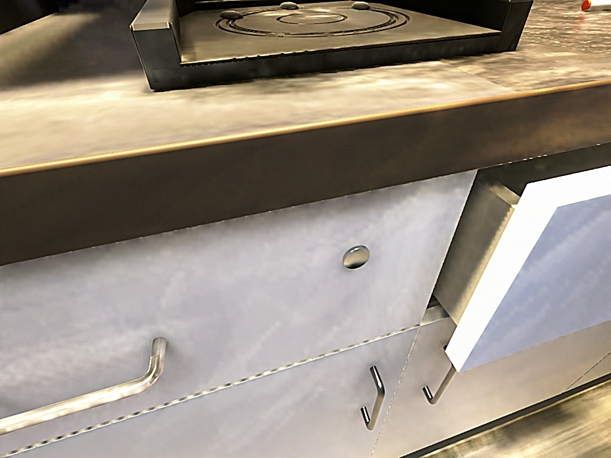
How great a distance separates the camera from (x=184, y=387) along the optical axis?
9.26 inches

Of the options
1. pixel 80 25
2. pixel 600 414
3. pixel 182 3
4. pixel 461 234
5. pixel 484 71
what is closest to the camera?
pixel 484 71

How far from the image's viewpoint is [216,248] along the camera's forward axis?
0.162 meters

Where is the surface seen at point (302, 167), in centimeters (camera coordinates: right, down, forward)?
(-0.1, -2.5, 13.1)

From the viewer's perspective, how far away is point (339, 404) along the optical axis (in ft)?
1.157

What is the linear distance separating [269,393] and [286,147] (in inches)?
9.57

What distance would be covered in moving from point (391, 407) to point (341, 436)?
83mm

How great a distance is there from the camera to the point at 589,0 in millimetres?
306

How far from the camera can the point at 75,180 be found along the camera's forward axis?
10.7 centimetres

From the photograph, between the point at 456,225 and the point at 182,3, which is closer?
the point at 456,225

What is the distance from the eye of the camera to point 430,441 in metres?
0.633

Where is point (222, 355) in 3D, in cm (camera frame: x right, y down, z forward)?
(-5.9, 9.0, 22.4)

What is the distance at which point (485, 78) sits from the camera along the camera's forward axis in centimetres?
15.8

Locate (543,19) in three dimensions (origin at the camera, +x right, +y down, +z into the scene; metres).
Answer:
(0.214, -0.188, 0.282)

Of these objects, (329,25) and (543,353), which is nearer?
(329,25)

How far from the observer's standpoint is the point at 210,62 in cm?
15.1

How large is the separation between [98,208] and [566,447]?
1.096 m

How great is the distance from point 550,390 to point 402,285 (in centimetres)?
68.3

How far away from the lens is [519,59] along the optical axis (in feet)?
0.599

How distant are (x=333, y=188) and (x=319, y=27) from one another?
0.134 metres

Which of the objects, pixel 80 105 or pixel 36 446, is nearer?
pixel 80 105

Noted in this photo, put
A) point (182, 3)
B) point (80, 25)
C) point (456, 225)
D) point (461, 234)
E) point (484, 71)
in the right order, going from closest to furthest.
point (484, 71) < point (456, 225) < point (461, 234) < point (182, 3) < point (80, 25)

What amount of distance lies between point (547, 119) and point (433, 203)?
2.64 inches
